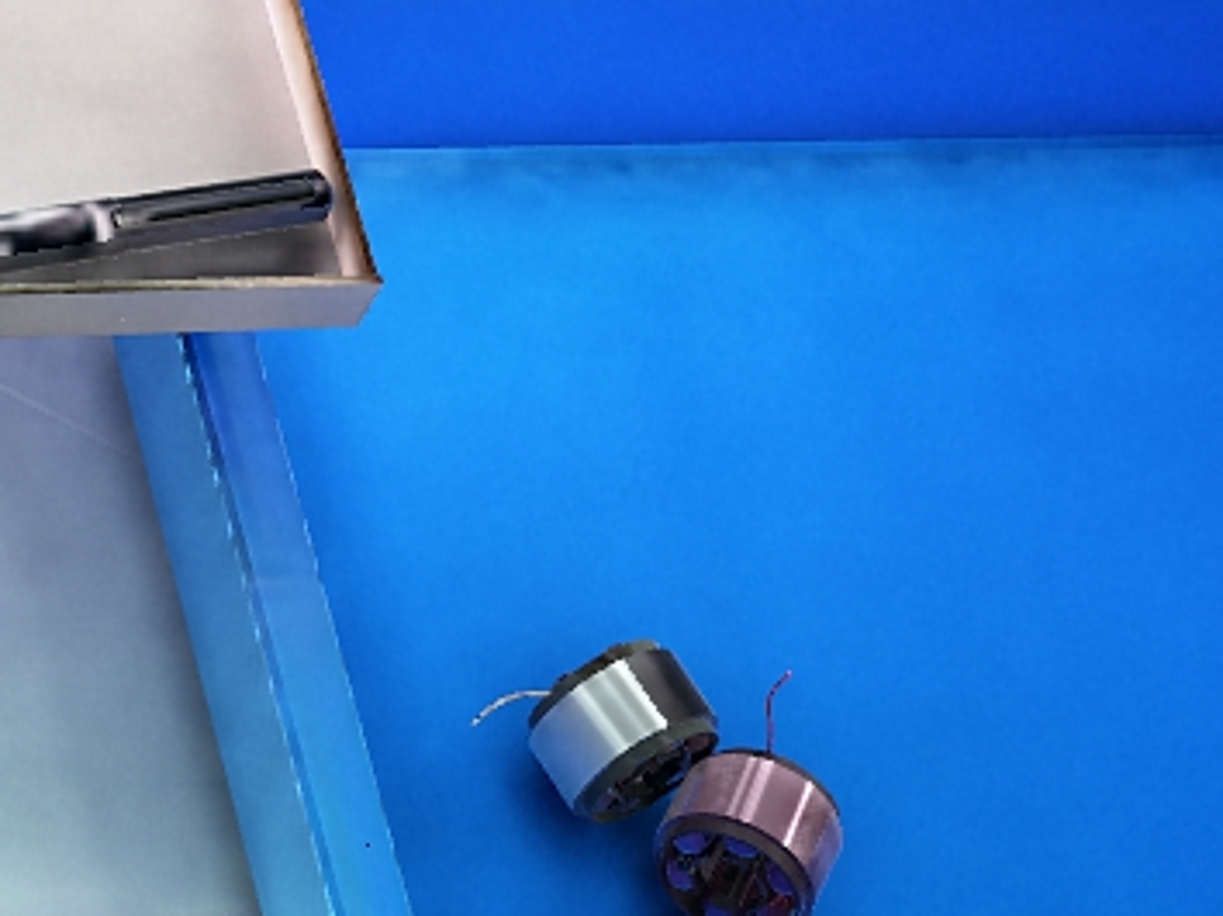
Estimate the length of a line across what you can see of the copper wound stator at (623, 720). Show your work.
Actual span ≈ 3.5 cm
Edges: (546, 772), (688, 677)
Apparent span = √((688 - 546)² + (772 - 677)²) = 171 px
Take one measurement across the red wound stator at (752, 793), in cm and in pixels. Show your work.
Actual span ≈ 3.1 cm
Edges: (677, 793), (828, 793)
Apparent span = 828 - 677 = 151 px
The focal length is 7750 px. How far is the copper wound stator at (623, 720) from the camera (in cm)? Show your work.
Distance from the camera = focal length × actual span / apparent span = 7750 × 3.5 / 171 = 158.6 cm
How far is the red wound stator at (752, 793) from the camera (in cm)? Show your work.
Distance from the camera = focal length × actual span / apparent span = 7750 × 3.1 / 151 = 159.1 cm
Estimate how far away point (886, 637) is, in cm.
167.1
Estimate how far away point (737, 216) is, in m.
1.73
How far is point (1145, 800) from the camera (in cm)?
166.8
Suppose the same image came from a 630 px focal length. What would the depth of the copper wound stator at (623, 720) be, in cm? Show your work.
Distance from the camera = focal length × actual span / apparent span = 630 × 3.5 / 171 = 12.9 cm
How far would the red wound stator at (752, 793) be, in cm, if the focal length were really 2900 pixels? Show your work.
Distance from the camera = focal length × actual span / apparent span = 2900 × 3.1 / 151 = 59.5 cm
